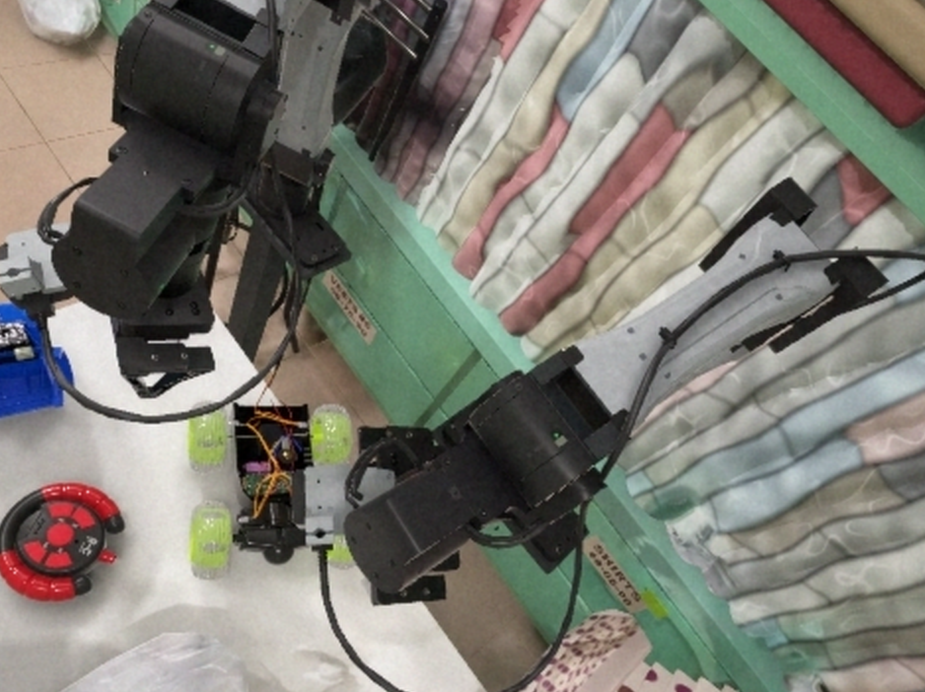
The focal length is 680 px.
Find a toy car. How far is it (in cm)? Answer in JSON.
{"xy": [212, 531], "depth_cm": 58.6}
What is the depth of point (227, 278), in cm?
199.5
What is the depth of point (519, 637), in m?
1.776
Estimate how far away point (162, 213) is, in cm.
36.5
